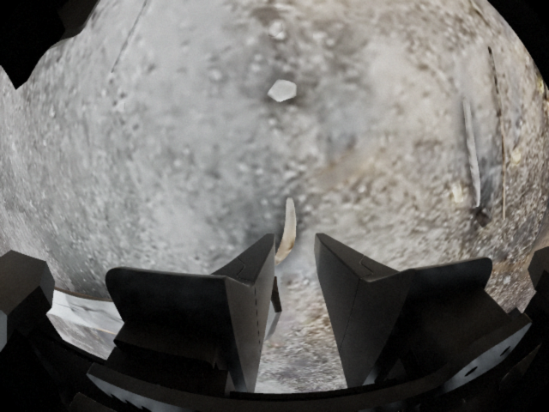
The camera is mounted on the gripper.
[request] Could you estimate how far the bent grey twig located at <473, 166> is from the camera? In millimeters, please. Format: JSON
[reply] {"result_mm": 107}
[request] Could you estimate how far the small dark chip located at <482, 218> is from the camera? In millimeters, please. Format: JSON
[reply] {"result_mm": 120}
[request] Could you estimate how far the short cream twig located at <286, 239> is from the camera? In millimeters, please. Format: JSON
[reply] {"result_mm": 134}
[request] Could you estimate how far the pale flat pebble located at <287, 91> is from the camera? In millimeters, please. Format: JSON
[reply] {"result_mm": 101}
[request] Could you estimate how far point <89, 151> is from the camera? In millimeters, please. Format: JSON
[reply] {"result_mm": 121}
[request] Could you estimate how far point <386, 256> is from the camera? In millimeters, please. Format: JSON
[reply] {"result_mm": 146}
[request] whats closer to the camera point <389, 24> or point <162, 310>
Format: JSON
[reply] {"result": "point <162, 310>"}
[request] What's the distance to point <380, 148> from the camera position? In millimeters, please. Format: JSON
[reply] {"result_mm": 115}
